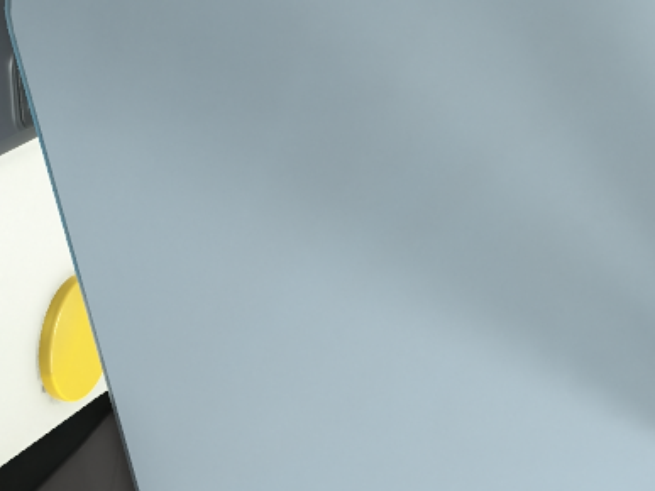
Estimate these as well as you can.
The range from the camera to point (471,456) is 11.0 cm.
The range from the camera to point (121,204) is 9.5 cm.
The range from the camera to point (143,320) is 10.2 cm.
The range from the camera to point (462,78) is 8.7 cm.
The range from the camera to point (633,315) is 9.9 cm.
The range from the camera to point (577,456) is 10.9 cm.
